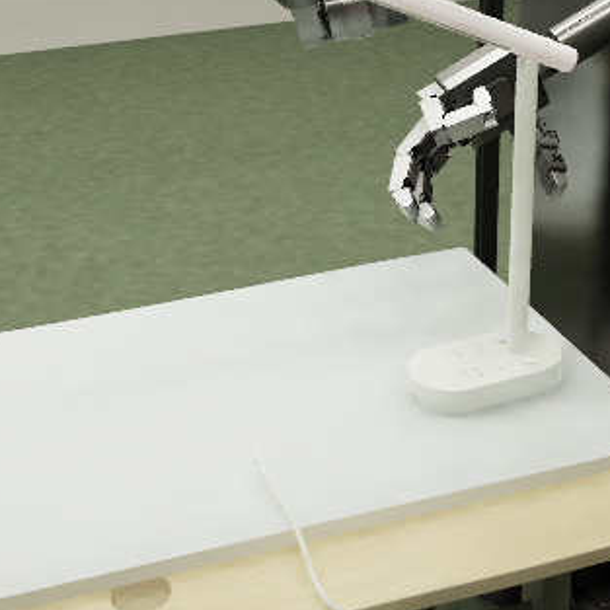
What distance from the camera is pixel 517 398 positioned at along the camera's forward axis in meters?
1.309

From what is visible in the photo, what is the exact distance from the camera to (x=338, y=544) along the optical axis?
1.142m

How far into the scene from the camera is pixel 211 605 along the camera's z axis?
1.076m

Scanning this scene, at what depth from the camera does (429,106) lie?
1315 mm

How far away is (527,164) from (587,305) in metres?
0.473

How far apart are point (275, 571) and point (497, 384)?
0.329 metres

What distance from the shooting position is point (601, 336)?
169.0cm

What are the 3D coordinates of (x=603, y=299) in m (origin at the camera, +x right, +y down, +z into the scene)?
(0.404, -0.008, 1.663)

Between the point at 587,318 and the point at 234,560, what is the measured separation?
0.731 metres

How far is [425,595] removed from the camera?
1.081 m

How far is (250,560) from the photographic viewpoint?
1.127m

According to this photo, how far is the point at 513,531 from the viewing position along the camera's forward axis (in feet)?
3.771

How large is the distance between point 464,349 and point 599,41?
14.43 inches

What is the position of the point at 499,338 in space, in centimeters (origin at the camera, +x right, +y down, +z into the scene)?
(21.6, 3.6, 136.5)

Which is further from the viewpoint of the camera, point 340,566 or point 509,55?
point 509,55

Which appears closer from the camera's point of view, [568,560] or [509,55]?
[568,560]
